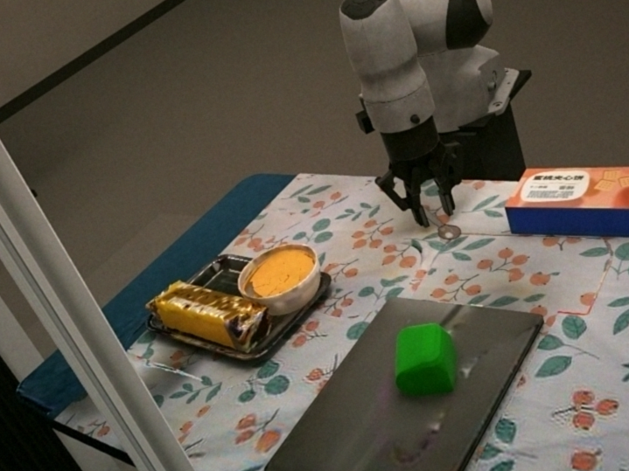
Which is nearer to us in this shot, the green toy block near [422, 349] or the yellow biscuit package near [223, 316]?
the green toy block

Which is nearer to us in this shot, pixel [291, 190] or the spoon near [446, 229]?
the spoon near [446, 229]

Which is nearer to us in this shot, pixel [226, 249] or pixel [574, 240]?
pixel [574, 240]

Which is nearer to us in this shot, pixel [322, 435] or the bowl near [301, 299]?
pixel [322, 435]

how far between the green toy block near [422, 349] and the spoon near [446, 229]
33.3 cm

